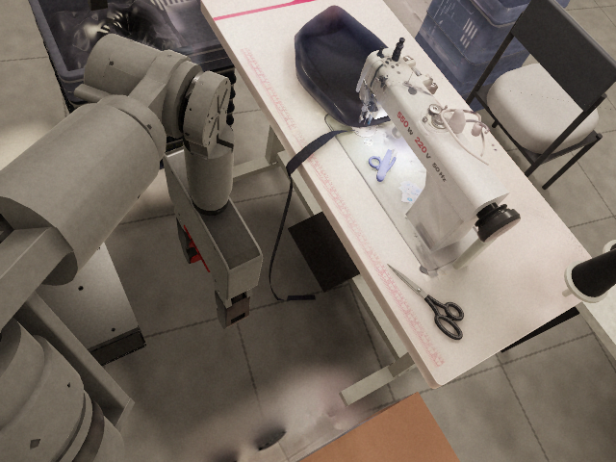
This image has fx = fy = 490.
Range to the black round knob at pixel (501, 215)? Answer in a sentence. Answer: In this image, the depth of the black round knob at pixel (501, 215) is roughly 923 millimetres.
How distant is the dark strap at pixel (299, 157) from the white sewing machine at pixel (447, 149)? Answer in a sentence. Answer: The direct distance between the white sewing machine at pixel (447, 149) and the dark strap at pixel (299, 157) works out to 357 millimetres.
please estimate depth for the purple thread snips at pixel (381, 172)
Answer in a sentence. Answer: In camera coordinates, the purple thread snips at pixel (381, 172) has a depth of 1189 millimetres.
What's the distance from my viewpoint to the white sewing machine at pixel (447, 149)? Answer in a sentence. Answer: From the lens, the white sewing machine at pixel (447, 149) is about 976 millimetres away.
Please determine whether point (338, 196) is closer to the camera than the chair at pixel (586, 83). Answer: yes
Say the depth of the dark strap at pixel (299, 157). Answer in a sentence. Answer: The estimated depth of the dark strap at pixel (299, 157) from the camera is 1177 millimetres.
